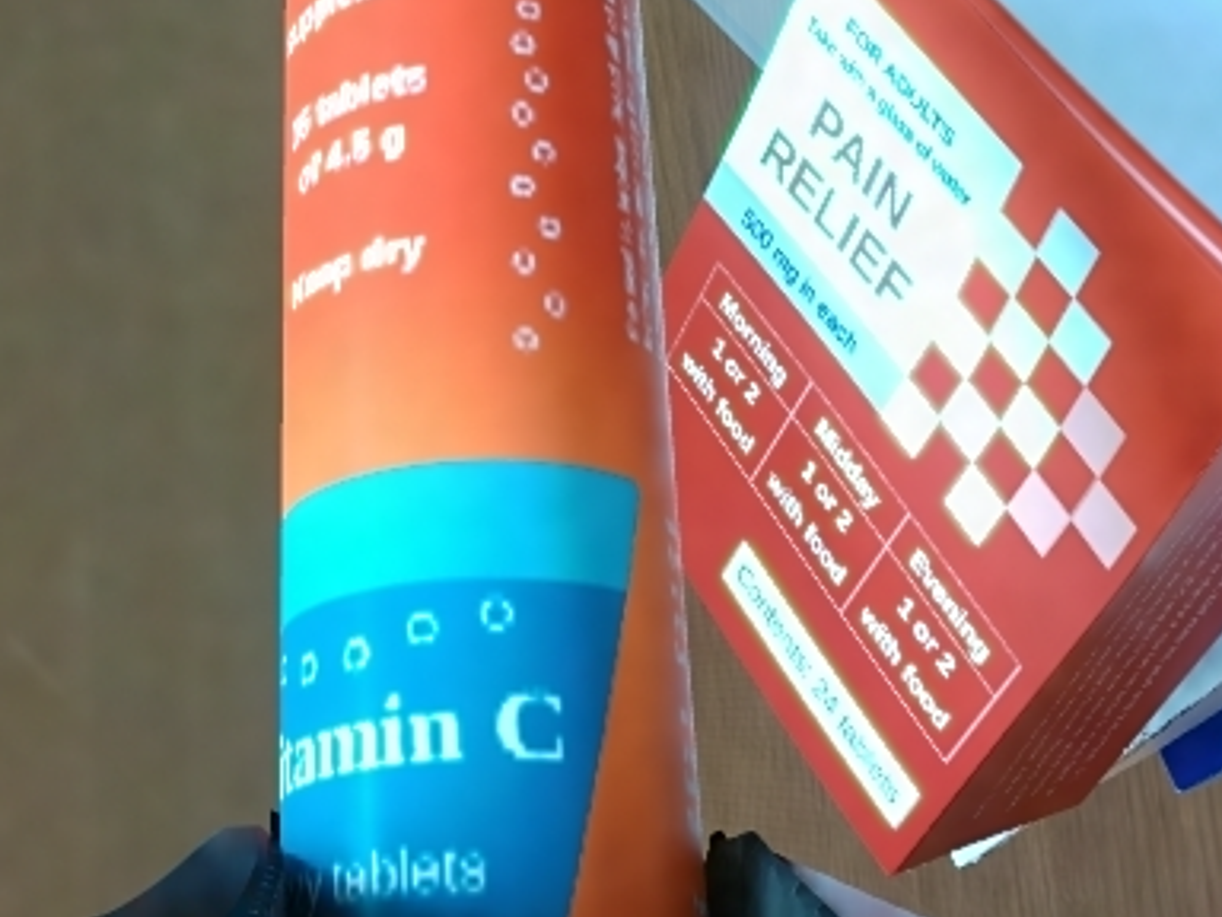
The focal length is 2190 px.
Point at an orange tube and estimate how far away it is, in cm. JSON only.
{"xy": [447, 514], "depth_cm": 14.2}
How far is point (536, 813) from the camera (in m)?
0.13
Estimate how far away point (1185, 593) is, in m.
0.22
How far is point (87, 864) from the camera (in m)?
0.52
